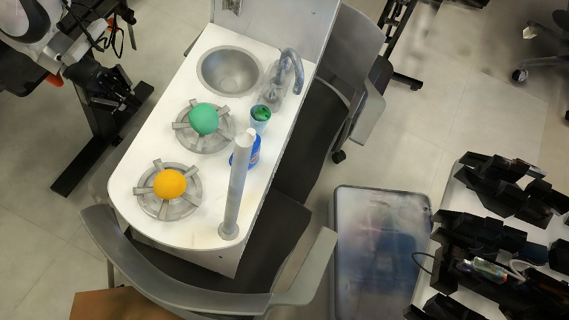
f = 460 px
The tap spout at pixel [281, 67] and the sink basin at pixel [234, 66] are 19 cm apart.
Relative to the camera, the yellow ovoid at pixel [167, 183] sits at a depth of 89 cm.
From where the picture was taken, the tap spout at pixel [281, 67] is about 106 cm away.
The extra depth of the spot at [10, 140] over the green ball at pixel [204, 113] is 91 cm.
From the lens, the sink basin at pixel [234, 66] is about 120 cm away.
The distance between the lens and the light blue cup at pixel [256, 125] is 101 cm.
